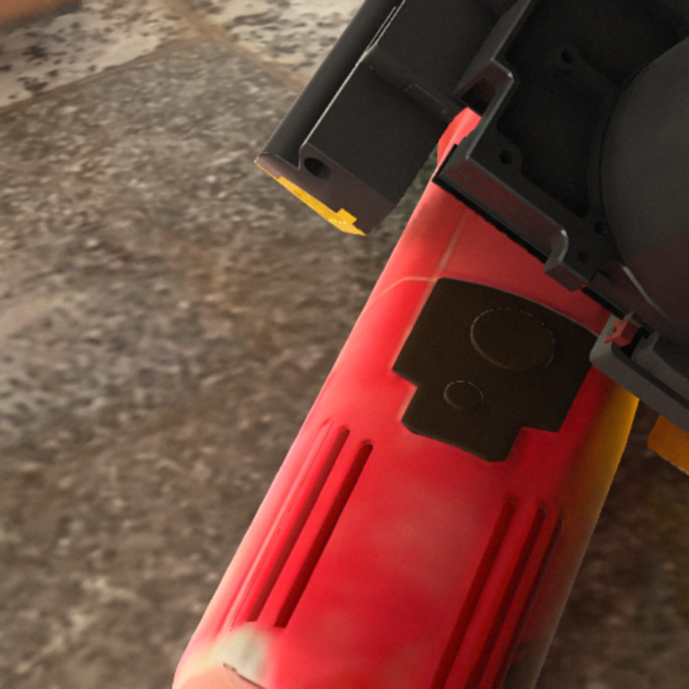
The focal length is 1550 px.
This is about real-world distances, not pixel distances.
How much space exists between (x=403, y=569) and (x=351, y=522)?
1.3 cm

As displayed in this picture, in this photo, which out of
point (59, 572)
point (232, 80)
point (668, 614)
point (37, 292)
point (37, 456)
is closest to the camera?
point (668, 614)

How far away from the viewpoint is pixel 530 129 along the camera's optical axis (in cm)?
26.3

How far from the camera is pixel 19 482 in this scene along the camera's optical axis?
0.38 metres

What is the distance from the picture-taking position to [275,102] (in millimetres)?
526

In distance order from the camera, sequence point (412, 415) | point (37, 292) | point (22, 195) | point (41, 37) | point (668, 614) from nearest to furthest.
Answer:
point (412, 415)
point (668, 614)
point (37, 292)
point (22, 195)
point (41, 37)

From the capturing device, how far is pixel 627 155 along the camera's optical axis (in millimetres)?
253

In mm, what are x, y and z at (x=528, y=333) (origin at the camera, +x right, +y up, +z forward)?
(37, 2, 309)

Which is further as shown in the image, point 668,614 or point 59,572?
point 59,572

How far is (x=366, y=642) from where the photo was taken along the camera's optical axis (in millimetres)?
255

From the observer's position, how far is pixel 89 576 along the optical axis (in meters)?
0.36

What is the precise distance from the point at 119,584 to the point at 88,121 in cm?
21.8

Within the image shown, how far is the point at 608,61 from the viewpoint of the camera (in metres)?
0.27

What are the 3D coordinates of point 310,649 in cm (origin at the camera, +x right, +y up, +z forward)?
(-0.6, -5.0, 25.3)

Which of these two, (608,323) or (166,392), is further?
(166,392)

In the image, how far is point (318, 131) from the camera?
0.903ft

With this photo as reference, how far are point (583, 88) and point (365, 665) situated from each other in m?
0.10

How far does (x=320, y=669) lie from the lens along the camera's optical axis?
0.25 meters

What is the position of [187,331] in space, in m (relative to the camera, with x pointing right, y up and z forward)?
(-0.043, 0.004, 0.428)

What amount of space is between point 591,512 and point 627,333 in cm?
5.1

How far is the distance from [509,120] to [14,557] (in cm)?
17.1

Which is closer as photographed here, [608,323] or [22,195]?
[608,323]

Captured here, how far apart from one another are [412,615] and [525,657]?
0.03 metres
